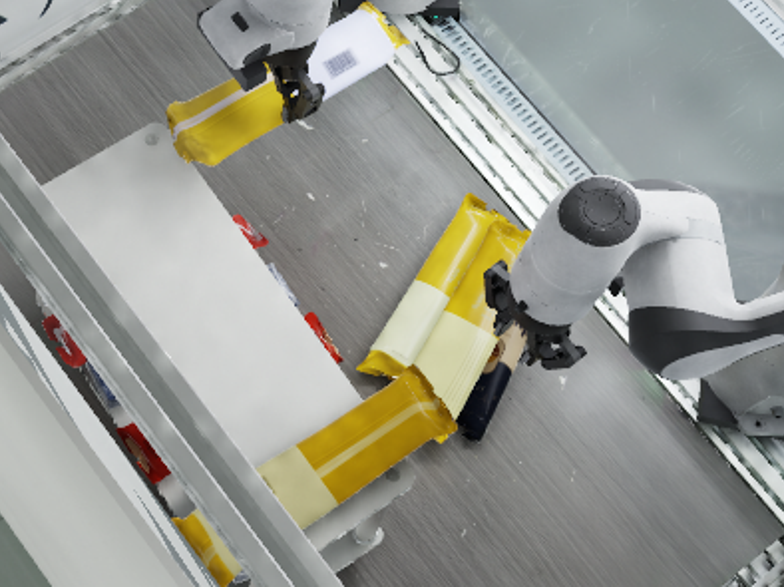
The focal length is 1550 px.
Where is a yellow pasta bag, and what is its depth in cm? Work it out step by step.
Pixel: (458, 249)
Edge pixels: (374, 374), (487, 209)
Size in the image = sqrt((487 - 374)**2 + (374 - 209)**2) = 200 px
True size ~ 27.4 cm
Depth = focal length * true size / size in the image = 1550 * 27.4 / 200 = 212.3 cm
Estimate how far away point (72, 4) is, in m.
2.223
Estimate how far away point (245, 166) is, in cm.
211.1
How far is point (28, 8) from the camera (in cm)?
215.1
